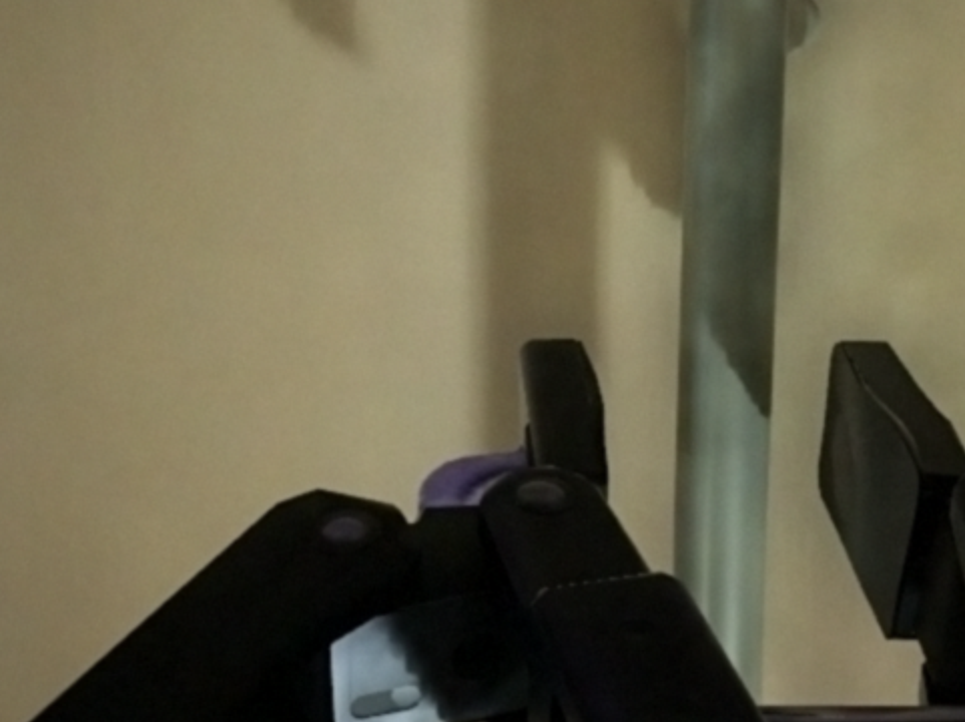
lateral/vertical alignment correction for the spot at pixel (x=917, y=23)
[1] right: 0.031 m; up: 0.043 m
[2] left: 0.031 m; up: 0.043 m
[3] right: 0.031 m; down: 0.043 m
[4] left: 0.031 m; down: 0.043 m
1
